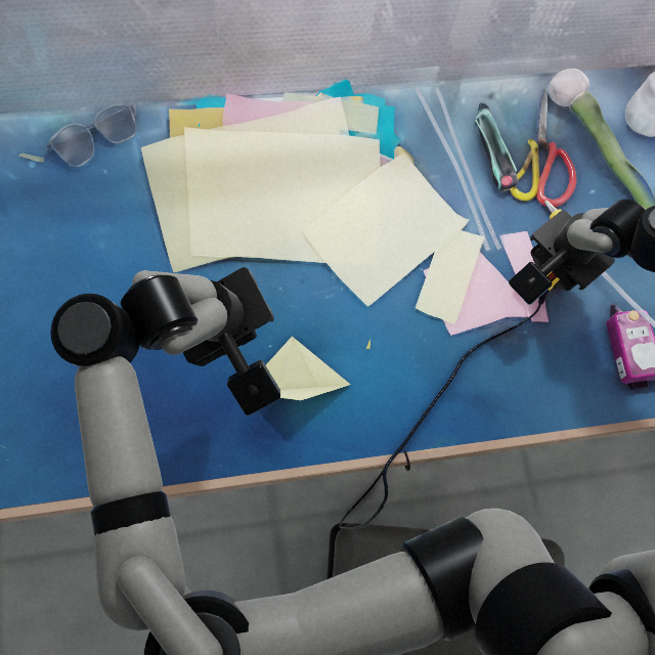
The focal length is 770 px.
- larger camera distance the surface at (635, 463) or the black power cord near (388, 463): the surface at (635, 463)
- camera range to the pale yellow paper sheet near (443, 286): 112 cm
- closest between the surface at (538, 450) and the yellow folded paper triangle near (310, 380): the yellow folded paper triangle near (310, 380)
- farther one between the purple power strip near (639, 359) and the surface at (642, 457): the surface at (642, 457)
- the surface at (336, 190) distance from lens: 116 cm
- deeper of the surface at (47, 617) and the pink paper sheet near (492, 293): the surface at (47, 617)
